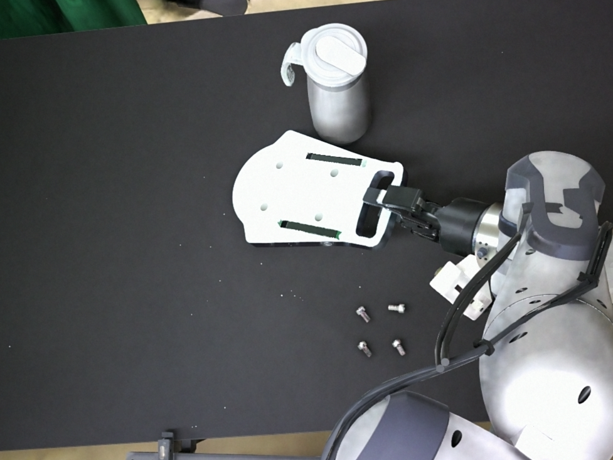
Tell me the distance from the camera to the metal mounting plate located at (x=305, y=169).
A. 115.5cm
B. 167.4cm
A. 115.5cm
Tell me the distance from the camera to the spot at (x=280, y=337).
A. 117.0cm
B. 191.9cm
A. 117.0cm
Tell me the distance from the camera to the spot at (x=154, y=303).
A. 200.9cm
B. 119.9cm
B. 119.9cm
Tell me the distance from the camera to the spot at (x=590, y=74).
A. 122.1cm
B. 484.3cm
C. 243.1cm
A. 122.1cm
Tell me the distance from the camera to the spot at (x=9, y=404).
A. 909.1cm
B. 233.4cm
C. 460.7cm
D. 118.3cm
D. 118.3cm
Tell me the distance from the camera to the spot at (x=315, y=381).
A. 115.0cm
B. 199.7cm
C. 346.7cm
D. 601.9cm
A. 115.0cm
